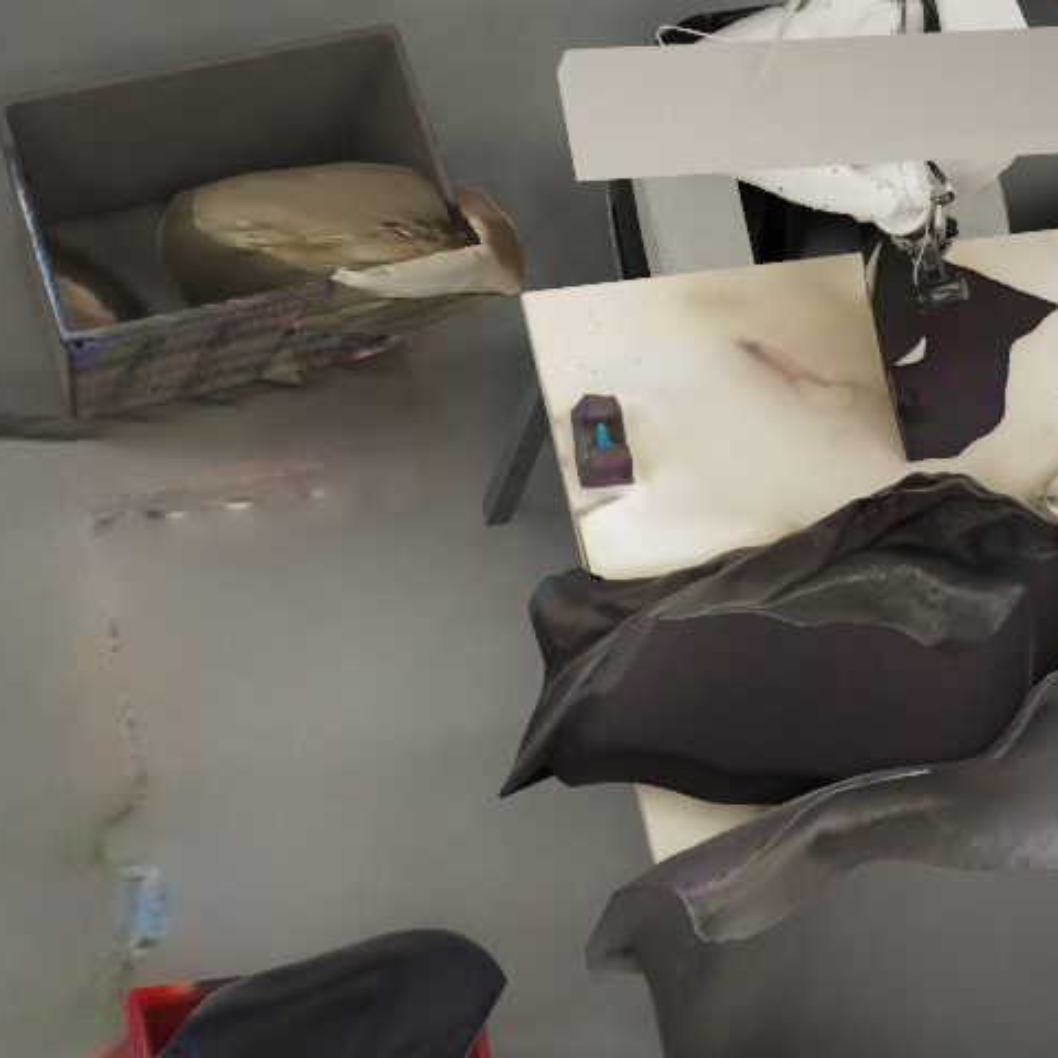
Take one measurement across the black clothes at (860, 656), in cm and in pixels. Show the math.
Actual size ≈ 35.1 cm
Edges: (798, 531), (915, 766)
Size in the image = sqrt((915 - 798)^2 + (766 - 531)^2) = 263 px
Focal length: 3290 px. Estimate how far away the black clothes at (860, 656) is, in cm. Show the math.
Depth = focal length * actual size / size in the image = 3290 * 35.1 / 263 = 439.1 cm
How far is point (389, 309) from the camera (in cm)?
506.5
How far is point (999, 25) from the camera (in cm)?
427.9
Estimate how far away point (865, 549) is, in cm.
438.4
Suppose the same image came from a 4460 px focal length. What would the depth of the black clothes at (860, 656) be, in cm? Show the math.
Depth = focal length * actual size / size in the image = 4460 * 35.1 / 263 = 595.2 cm
